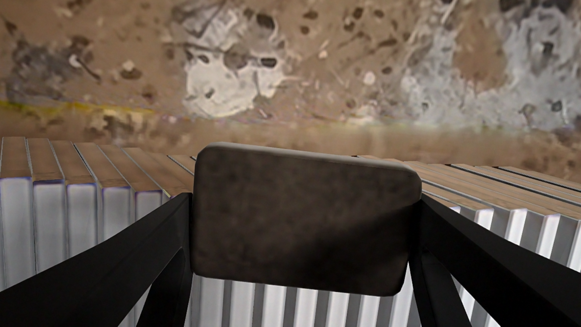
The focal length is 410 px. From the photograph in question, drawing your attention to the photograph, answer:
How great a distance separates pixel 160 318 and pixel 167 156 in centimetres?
21.2

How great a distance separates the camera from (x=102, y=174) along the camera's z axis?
0.220 meters

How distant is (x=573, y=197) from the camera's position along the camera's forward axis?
228 mm

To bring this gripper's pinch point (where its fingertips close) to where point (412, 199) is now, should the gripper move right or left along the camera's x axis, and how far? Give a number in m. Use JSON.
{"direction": "right", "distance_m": 0.026}

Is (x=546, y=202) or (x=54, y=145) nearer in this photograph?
(x=546, y=202)

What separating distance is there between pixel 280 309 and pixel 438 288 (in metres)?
0.137

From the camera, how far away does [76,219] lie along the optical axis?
203 mm

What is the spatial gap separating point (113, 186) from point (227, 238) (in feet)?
0.412

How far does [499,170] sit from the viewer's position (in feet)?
0.943

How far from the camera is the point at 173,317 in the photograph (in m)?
0.090

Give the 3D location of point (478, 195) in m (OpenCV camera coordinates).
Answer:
(0.098, 0.017, 0.212)

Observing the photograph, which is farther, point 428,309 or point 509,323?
point 428,309

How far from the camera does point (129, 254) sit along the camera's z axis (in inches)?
2.63

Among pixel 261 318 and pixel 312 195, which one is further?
pixel 261 318

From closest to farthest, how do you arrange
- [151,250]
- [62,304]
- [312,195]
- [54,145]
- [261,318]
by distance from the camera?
[62,304] → [151,250] → [312,195] → [261,318] → [54,145]

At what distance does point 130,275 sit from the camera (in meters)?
0.067

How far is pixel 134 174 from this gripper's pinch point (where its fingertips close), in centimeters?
14.8

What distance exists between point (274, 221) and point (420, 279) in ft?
0.122

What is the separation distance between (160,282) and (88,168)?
0.166 meters

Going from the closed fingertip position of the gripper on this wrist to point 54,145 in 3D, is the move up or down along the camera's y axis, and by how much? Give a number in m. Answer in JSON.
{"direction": "up", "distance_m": 0.026}

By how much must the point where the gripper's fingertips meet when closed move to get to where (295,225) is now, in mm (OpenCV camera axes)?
(-2, 2, -11)

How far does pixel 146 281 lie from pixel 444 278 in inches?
2.56

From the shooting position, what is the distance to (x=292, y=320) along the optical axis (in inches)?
8.29

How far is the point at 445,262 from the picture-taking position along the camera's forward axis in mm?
83

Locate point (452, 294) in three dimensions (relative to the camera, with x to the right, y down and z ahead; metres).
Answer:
(0.037, 0.030, 0.092)

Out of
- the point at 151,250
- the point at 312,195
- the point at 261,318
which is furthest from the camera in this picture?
the point at 261,318

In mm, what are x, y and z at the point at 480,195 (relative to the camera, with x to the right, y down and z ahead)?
(100, 17, 214)
